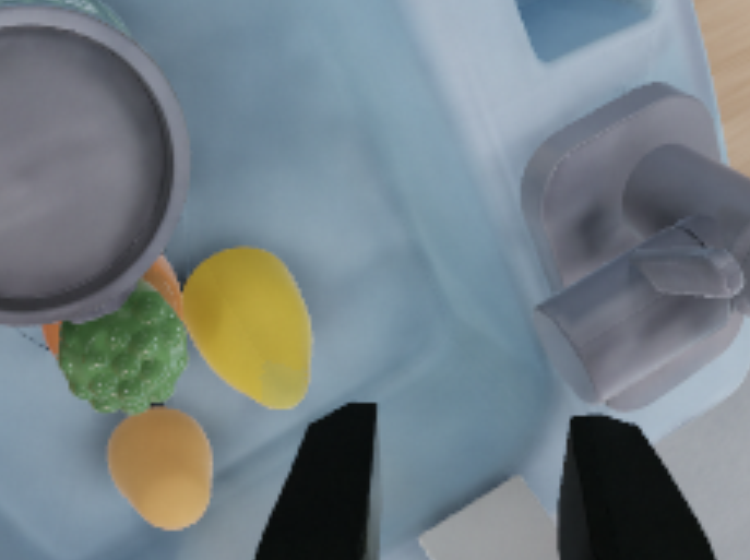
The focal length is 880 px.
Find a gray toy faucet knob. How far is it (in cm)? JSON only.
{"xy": [682, 306], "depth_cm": 17.2}
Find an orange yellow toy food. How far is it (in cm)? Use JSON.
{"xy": [178, 479], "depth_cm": 23.5}
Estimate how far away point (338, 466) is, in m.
0.129
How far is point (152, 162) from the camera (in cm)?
16.7
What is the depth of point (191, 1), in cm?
20.1
